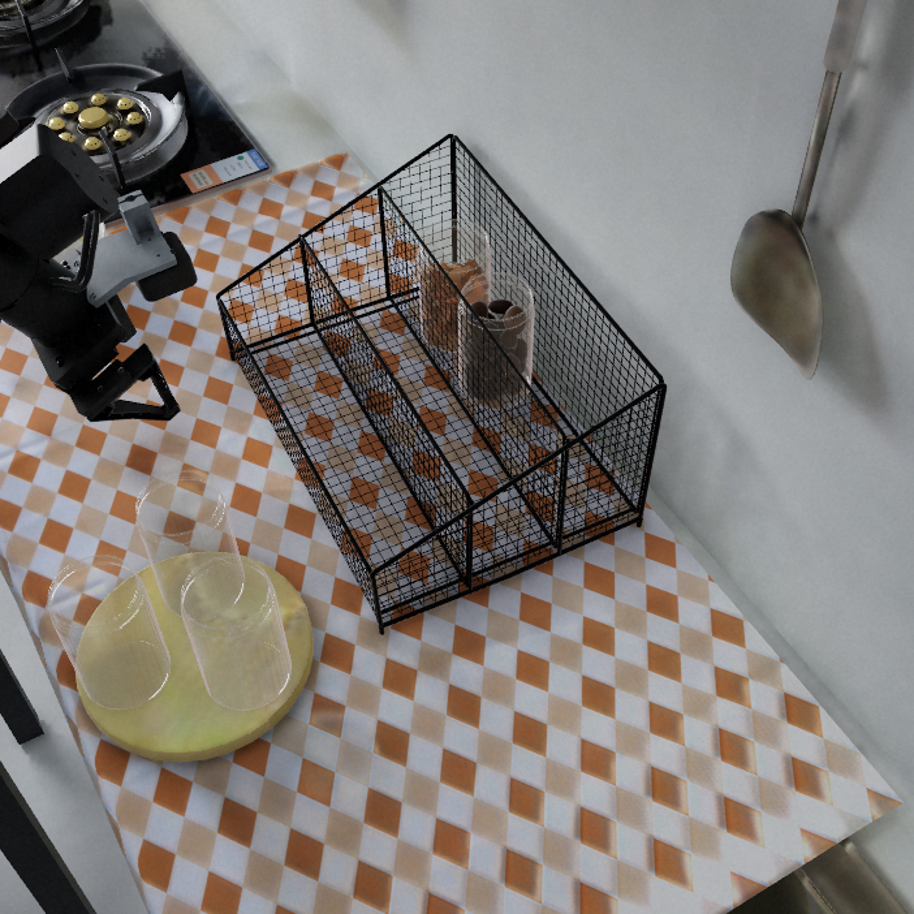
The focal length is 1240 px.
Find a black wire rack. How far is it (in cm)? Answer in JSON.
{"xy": [642, 498], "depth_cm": 123.8}
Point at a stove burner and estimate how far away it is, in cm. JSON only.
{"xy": [91, 78], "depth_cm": 176.0}
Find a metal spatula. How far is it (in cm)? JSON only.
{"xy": [770, 241], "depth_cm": 93.6}
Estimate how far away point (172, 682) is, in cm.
113.5
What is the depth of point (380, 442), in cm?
133.5
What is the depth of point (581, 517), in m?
1.259
